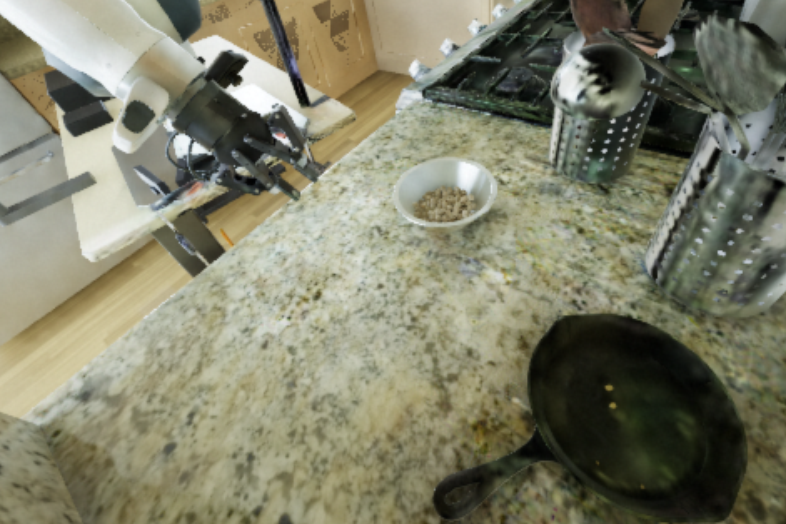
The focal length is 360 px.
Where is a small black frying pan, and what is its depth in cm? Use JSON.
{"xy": [614, 391], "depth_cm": 33.2}
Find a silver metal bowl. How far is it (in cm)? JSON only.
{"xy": [461, 174], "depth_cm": 53.9}
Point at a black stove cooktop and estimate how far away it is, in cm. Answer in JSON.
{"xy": [431, 92], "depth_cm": 75.9}
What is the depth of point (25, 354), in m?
1.563
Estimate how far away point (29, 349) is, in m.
1.579
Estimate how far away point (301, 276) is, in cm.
48.6
